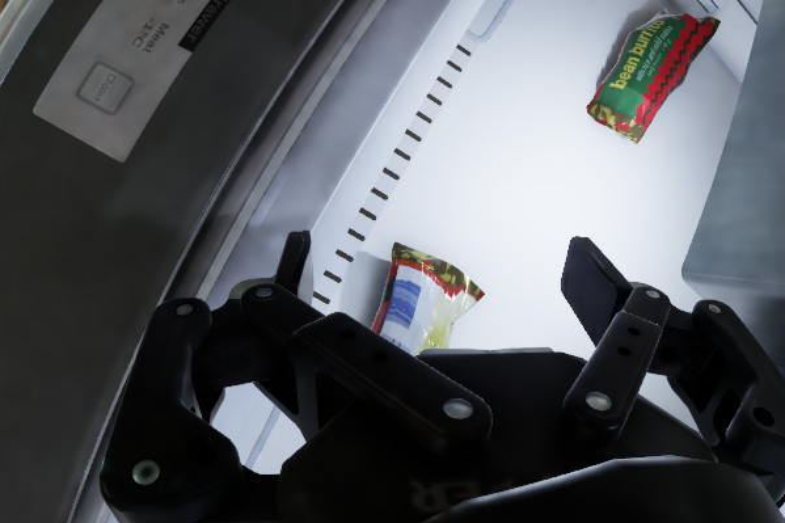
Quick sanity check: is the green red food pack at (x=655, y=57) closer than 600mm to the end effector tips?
Yep
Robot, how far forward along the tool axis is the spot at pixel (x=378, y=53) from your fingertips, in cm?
7.2cm
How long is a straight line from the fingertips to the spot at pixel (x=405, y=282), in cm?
14.5cm
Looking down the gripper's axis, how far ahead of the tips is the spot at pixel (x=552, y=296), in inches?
6.3in
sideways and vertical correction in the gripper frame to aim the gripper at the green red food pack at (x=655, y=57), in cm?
Right: 22.1cm, up: 7.1cm
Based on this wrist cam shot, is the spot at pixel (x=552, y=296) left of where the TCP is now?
Nope
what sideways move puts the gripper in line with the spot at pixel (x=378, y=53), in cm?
Left: 1.8cm
